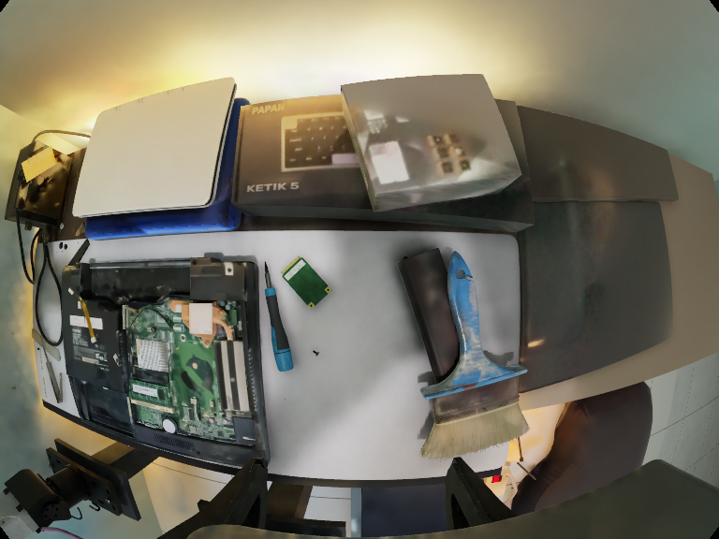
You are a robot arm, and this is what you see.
Between the dark keyboard box at pixel (300, 149) and the carton at pixel (437, 143), the object deeper in the scene is the dark keyboard box.
The blue black screwdriver at pixel (280, 353) sits 11.6 in from the camera.
The dark grey flat panel at pixel (580, 312) sits 11.9 in from the camera.
The estimated depth of the blue handled brush at pixel (468, 417) from the camera is 10.4 in.
The scene depth at the white laptop at pixel (163, 128) is 11.1 in.
Seen from the camera, pixel (338, 435) lies at a depth of 11.9 in.
Seen from the camera, pixel (201, 253) lies at a depth of 12.7 in.
